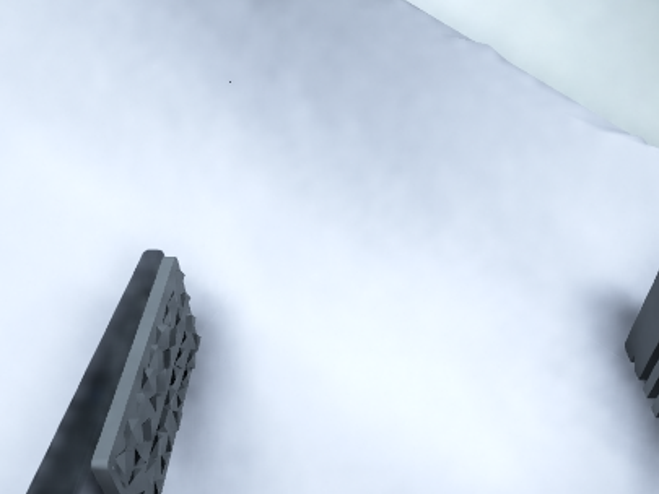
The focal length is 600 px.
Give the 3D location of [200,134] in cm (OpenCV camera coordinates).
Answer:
(-2.7, -2.3, 12.5)

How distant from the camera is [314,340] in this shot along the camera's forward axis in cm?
11.4

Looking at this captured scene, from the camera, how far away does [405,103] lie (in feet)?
0.413

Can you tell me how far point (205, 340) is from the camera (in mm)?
115

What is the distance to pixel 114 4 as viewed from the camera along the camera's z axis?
0.133 metres

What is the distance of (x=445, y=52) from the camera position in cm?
12.9

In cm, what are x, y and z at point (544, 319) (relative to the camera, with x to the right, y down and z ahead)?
(4.1, 1.4, 11.3)

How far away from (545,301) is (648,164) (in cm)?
3.7

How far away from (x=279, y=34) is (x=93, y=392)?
0.281ft

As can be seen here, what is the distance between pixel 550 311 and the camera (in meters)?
0.114

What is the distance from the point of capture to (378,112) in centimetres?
12.5

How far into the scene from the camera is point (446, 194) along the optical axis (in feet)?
0.395

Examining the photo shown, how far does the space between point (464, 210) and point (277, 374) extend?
1.93 inches

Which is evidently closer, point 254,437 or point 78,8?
point 254,437

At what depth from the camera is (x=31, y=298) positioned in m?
0.118

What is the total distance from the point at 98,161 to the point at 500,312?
8.6cm

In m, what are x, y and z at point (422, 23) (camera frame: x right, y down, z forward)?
(0.020, -0.049, 0.131)

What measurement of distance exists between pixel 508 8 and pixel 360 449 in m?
0.101
